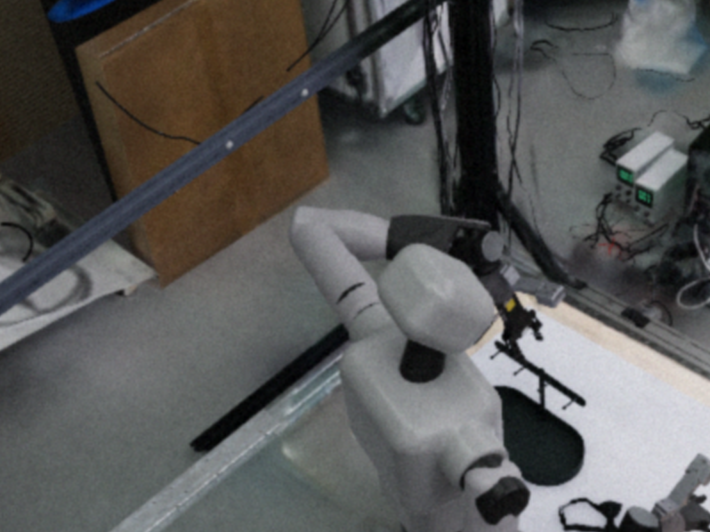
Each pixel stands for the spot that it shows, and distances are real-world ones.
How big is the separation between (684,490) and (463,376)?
501mm

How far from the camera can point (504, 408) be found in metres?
2.72

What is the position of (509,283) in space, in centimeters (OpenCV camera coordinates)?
(29.6, 3.4, 239.1)

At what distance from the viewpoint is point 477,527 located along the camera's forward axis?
1905 millimetres

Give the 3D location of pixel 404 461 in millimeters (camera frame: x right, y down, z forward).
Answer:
(78, 308, 1954)

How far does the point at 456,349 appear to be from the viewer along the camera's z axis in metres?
1.94

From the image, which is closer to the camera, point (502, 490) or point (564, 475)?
point (502, 490)

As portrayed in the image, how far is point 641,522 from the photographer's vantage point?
211.3cm

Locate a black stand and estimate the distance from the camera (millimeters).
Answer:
(525, 420), 2692 millimeters

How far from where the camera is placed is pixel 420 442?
6.332 feet

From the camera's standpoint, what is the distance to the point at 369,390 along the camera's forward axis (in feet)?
6.58

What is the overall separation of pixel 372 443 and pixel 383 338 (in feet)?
0.57

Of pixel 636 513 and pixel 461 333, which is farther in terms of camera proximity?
pixel 636 513

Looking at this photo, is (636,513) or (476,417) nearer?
(476,417)

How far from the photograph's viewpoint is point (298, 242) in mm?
2376

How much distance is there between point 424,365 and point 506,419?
77.8 centimetres

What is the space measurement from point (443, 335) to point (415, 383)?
0.433 ft

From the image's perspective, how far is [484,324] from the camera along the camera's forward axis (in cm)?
192.3
